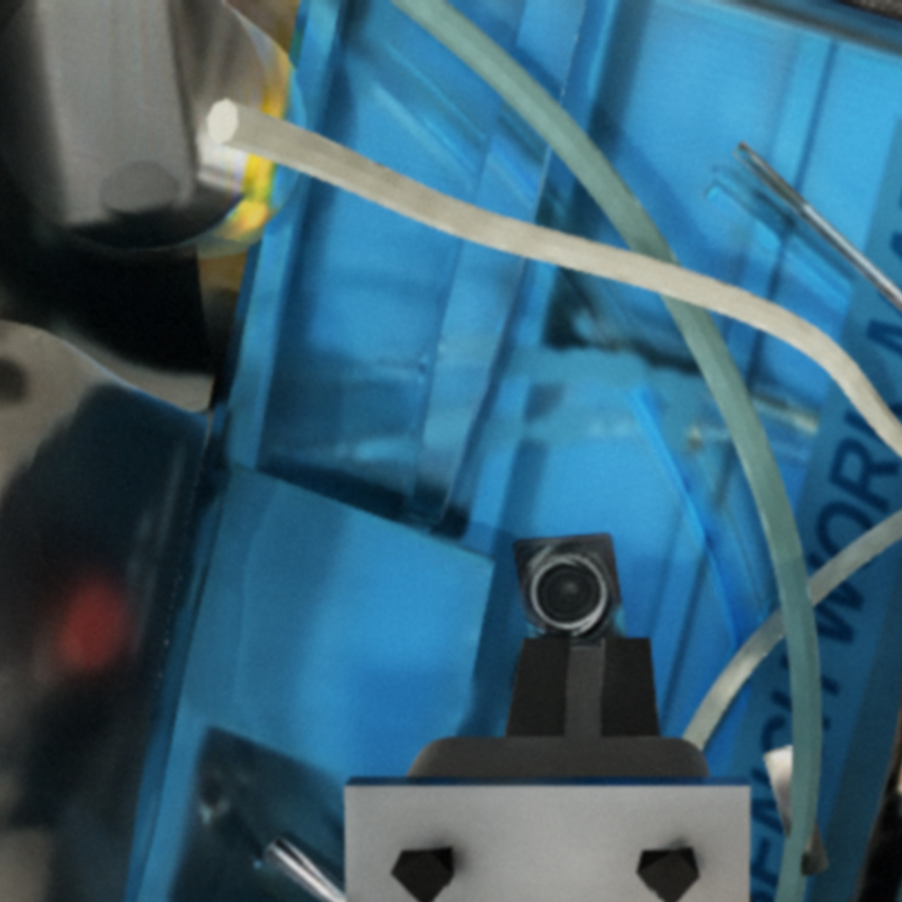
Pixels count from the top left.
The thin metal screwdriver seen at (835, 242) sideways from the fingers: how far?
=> 0.041 m to the right, approximately.
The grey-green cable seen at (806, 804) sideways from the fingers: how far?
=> 0.038 m to the right, approximately.
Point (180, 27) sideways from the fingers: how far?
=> 0.060 m to the left, approximately.
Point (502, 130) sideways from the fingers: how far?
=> 0.014 m to the left, approximately.
